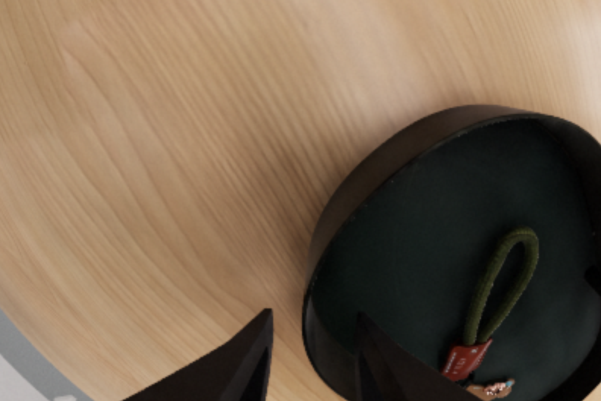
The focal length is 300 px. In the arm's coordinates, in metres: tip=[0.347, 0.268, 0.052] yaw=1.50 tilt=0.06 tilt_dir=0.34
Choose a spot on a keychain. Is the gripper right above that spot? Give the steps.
Keychain: pixel (469, 359)
Spot straight below the gripper: (314, 289)
Offset right in the image ≈ 0.087 m
Offset up in the image ≈ -0.043 m
Image right, in the arm's axes = (cos(yaw), sin(yaw)) = (cos(1.50), sin(1.50)) = (0.071, 0.997)
Image up, in the arm's axes = (-sin(yaw), cos(yaw)) = (-0.997, 0.071)
Move = offset right · image right + offset up · image up = 0.087 · (0.071, 0.997) + (-0.043) · (-0.997, 0.071) = (0.049, 0.084) m
Target = tip + move = (0.347, 0.268) + (0.049, 0.084) = (0.396, 0.352) m
Length of the move = √(0.049² + 0.084²) = 0.097 m
Lined up (within 0.02 m)? 0.097 ≥ 0.02, so no
